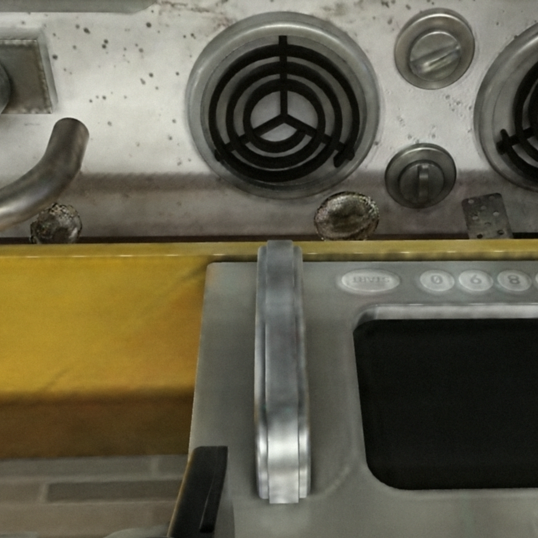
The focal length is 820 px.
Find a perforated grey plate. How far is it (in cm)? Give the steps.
Pixel: (491, 205)
Edge pixels: (466, 224), (507, 214)
Size in the image = sqrt((507 - 466)**2 + (224 - 214)**2) = 42 px
Physical size ~ 2.8 cm
Distance = focal length * physical size / size in the image = 820 * 2.8 / 42 = 54.7 cm
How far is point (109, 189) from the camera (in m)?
0.608
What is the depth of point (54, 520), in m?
0.413
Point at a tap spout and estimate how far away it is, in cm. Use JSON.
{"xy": [74, 139], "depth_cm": 43.1}
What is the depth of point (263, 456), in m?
0.249
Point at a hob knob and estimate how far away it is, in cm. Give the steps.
Pixel: (444, 54)
Edge pixels: (434, 27), (434, 81)
Size in the image = 81 - 27 = 54 px
Physical size ~ 3.4 cm
Distance = focal length * physical size / size in the image = 820 * 3.4 / 54 = 51.6 cm
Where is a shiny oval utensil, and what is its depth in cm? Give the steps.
Pixel: (345, 214)
Edge pixels: (314, 216), (379, 215)
Size in the image = sqrt((379 - 314)**2 + (216 - 215)**2) = 65 px
Physical size ~ 4.4 cm
Distance = focal length * physical size / size in the image = 820 * 4.4 / 65 = 55.5 cm
